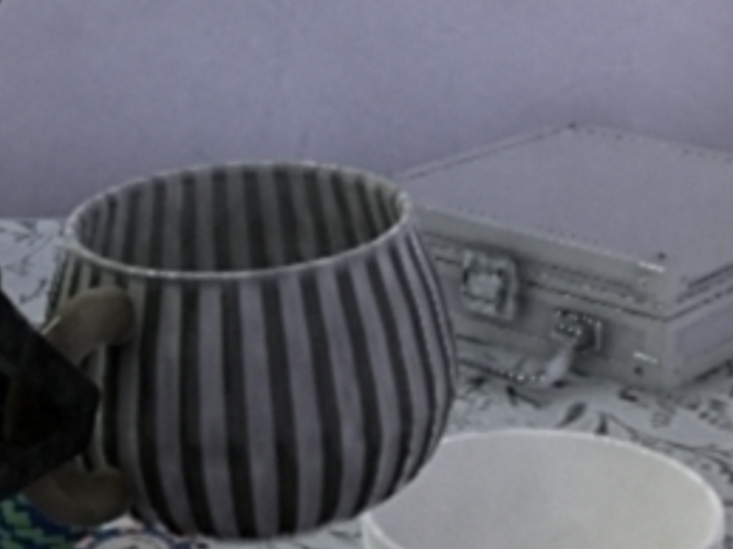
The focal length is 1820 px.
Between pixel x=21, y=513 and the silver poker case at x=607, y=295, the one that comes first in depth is pixel x=21, y=513.
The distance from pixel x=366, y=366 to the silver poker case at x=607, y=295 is 45.1 cm.
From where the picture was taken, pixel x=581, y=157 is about 101.7 cm away.
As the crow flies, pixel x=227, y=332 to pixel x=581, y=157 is 63.0 cm.
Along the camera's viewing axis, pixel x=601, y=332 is 86.2 cm out.
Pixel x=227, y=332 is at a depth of 41.1 cm.
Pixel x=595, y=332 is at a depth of 86.2 cm.
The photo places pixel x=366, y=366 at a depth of 42.0 cm.
